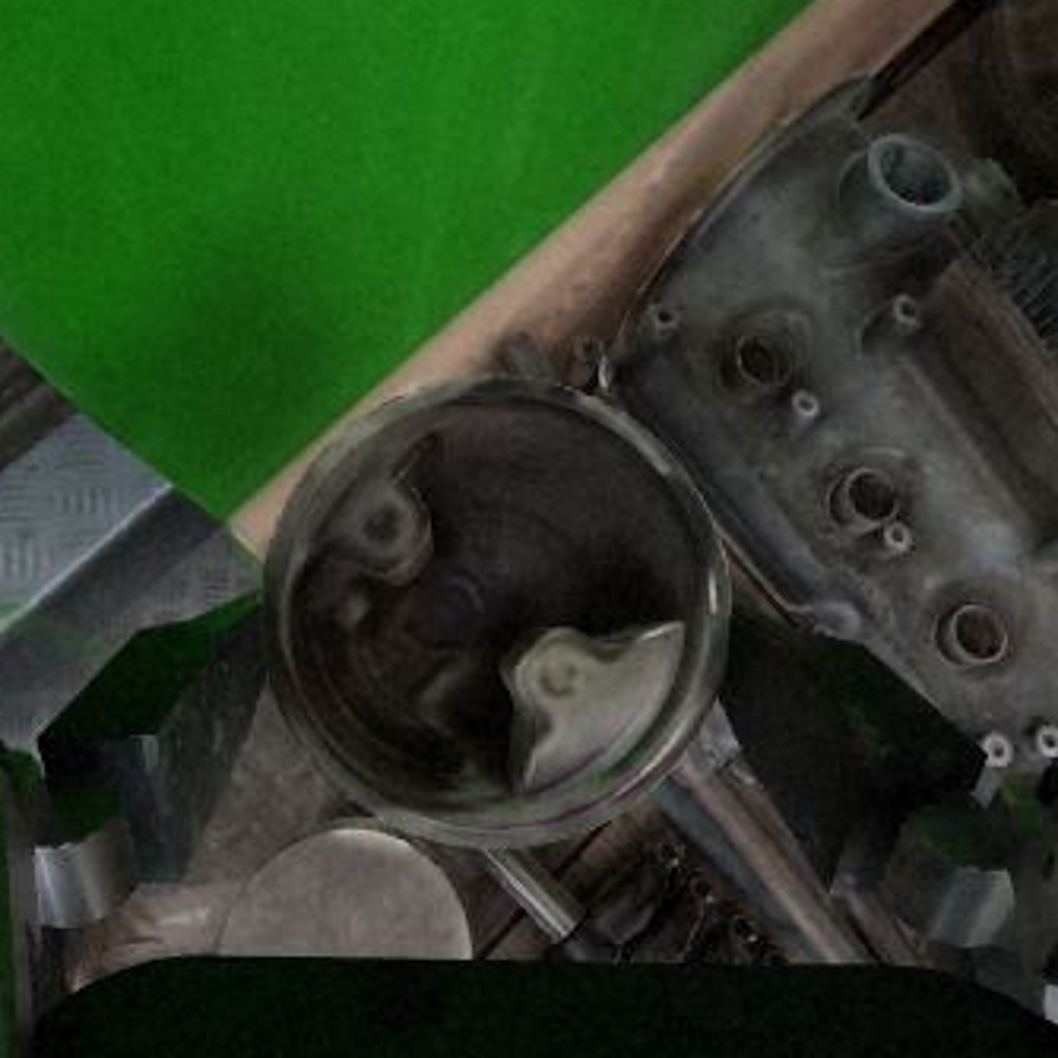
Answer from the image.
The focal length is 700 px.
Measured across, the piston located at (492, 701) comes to 7.6 cm.
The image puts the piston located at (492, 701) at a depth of 16.7 cm.
